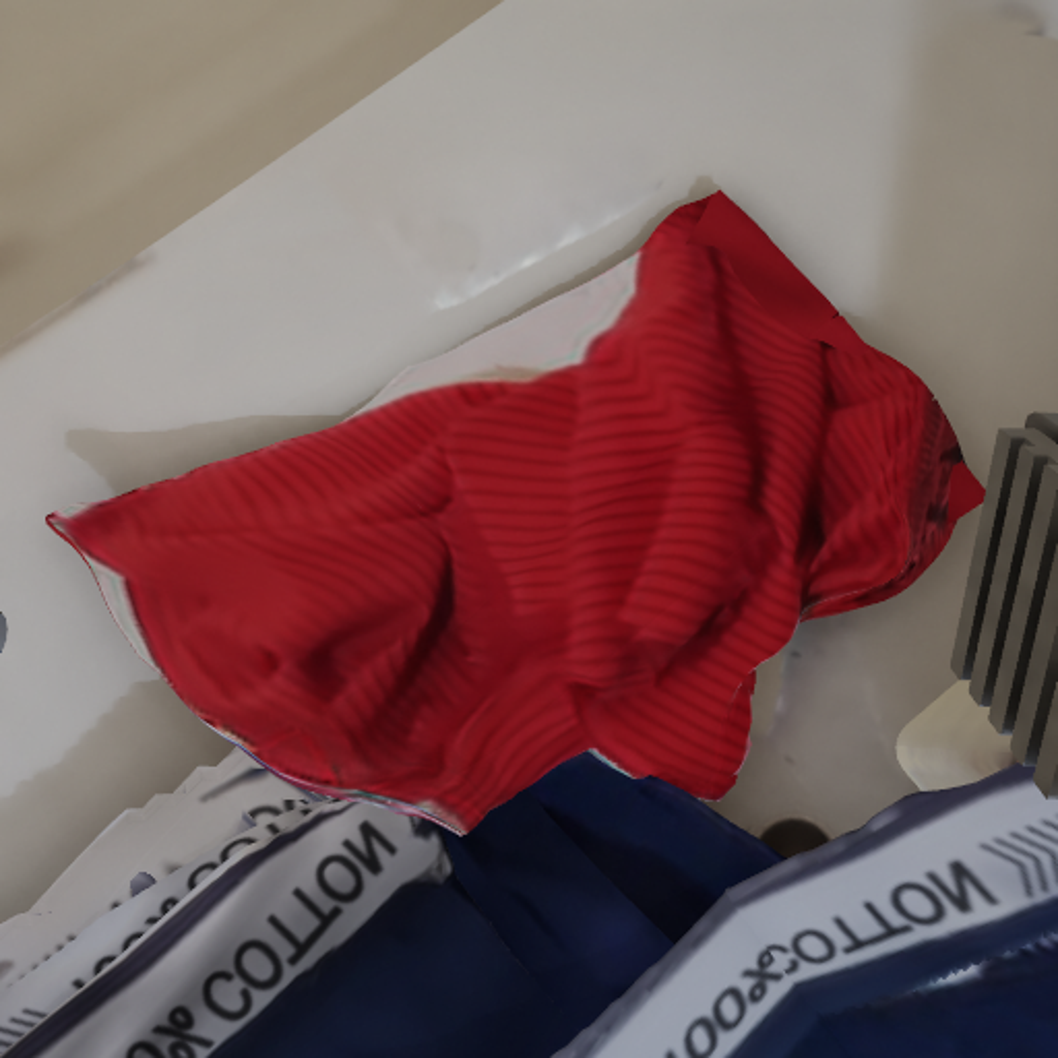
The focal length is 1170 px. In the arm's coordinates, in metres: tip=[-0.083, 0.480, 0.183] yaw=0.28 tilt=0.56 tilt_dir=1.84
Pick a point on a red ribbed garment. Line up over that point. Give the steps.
Red ribbed garment: pixel (691, 443)
Going straight down, the gripper lands at: (469, 642)
Error right in the picture ≈ 0.061 m
Error up in the picture ≈ 0.055 m
Picture right, in the arm's axes = (cos(yaw), sin(yaw)) = (cos(0.28), sin(0.28)) = (0.961, 0.276)
Picture up, in the arm's axes = (-sin(yaw), cos(yaw)) = (-0.276, 0.961)
Move = error right × picture right + error up × picture up = 0.061 × (0.961, 0.276) + 0.055 × (-0.276, 0.961) = (0.043, 0.070) m
Target = tip + move = (-0.083, 0.480) + (0.043, 0.070) = (-0.040, 0.550) m
Length of the move = √(0.043² + 0.070²) = 0.082 m
Lined up before the move (within 0.02 m)? 0.082 ≥ 0.02, so no
